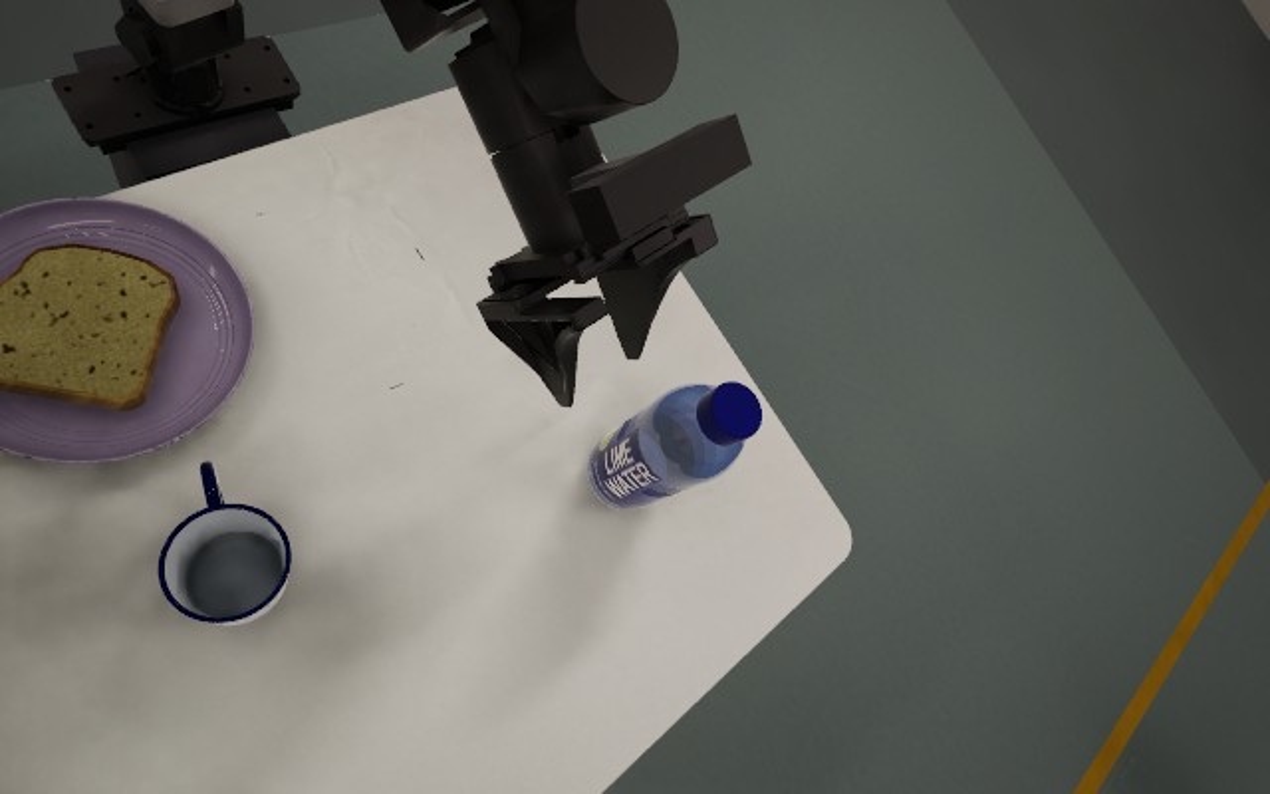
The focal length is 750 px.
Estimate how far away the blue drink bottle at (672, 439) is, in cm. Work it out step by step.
Physical span ≈ 6.9 cm
Opposite edges: (656, 398), (692, 486)
Apparent span = √((692 − 656)² + (486 − 398)²) = 95 px
Depth = focal length × physical span / apparent span = 750 × 6.9 / 95 = 54.5 cm
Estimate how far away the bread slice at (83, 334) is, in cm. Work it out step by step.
Physical span ≈ 11.6 cm
Opposite edges: (72, 402), (98, 246)
Apparent span = √((98 − 72)² + (402 − 246)²) = 158 px
Depth = focal length × physical span / apparent span = 750 × 11.6 / 158 = 55.1 cm
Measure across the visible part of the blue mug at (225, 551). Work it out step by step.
Physical span ≈ 7.1 cm
Opposite edges: (176, 528), (287, 580)
Apparent span = √((287 − 176)² + (580 − 528)²) = 123 px
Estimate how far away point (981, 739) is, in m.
1.730
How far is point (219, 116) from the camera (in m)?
0.736
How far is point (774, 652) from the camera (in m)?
1.584
